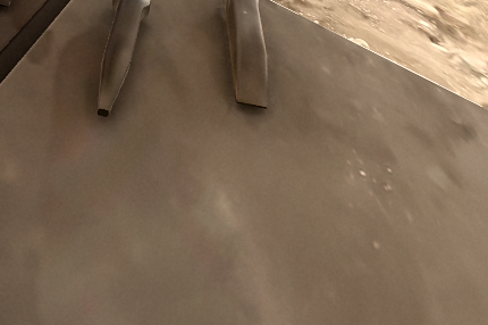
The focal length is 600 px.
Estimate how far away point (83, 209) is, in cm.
30.0
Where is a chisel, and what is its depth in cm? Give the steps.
Location: (247, 32)
Opposite edges: (229, 49), (265, 45)
Apparent size = √((265 − 229)² + (49 − 45)²) = 36 px
Physical size ≈ 2.5 cm
Distance from the camera = focal length × physical size / apparent size = 600 × 2.5 / 36 = 41.7 cm
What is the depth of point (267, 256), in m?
0.329
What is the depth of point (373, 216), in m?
0.385
